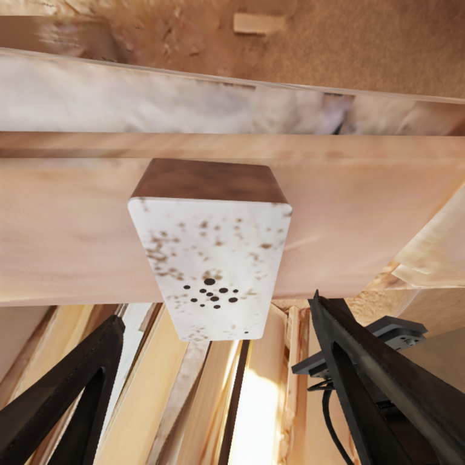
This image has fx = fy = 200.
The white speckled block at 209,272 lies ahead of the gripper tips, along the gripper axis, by 1.0 cm.
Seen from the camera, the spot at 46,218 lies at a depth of 11.1 cm.
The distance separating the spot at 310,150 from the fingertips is 9.5 cm.
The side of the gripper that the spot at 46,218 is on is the left.
